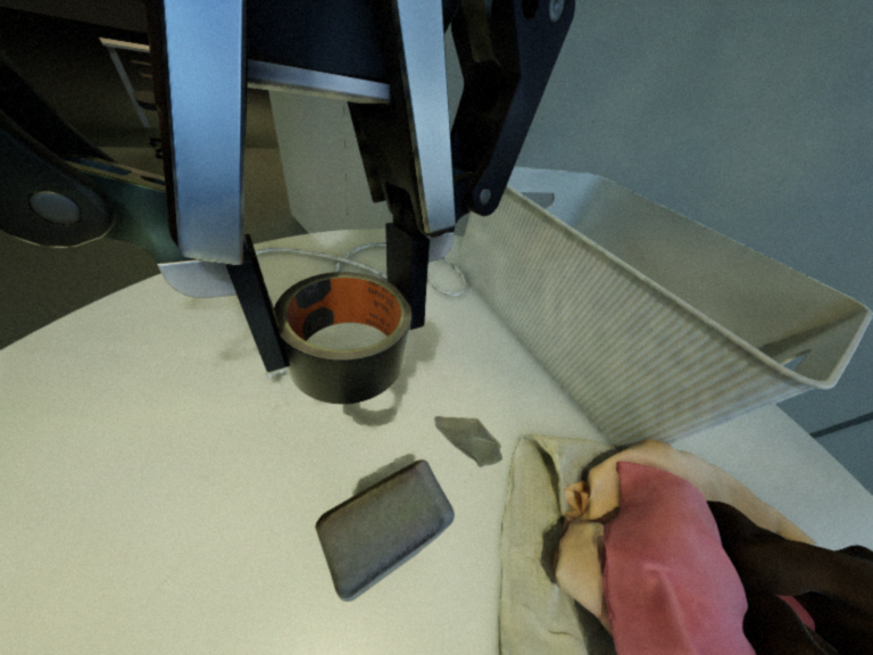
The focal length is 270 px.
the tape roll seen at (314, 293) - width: 4.0cm
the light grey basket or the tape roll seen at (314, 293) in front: The tape roll
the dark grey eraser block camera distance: 9.7cm
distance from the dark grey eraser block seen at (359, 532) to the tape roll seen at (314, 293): 8.9cm
